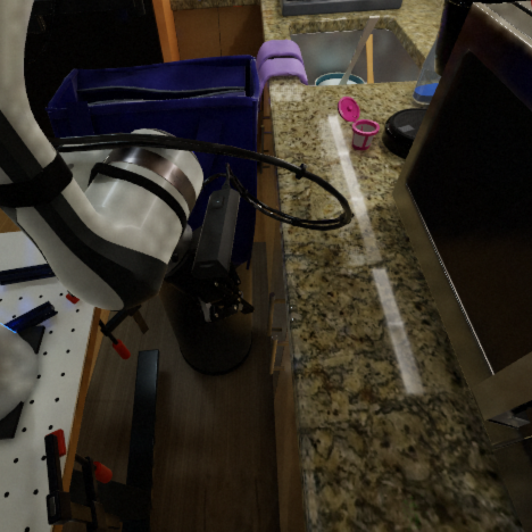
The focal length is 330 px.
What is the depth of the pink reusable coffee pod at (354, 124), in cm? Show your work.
Physical size ≈ 9.5 cm
Opposite edges: (337, 108), (371, 141)
Size in pixels = √((371 - 337)² + (141 - 108)²) = 47 px
Distance from the camera = focal length × physical size / size in pixels = 330 × 9.5 / 47 = 66.7 cm
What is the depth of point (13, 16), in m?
0.170
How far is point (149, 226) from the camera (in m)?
0.278
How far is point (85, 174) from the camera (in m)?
0.332
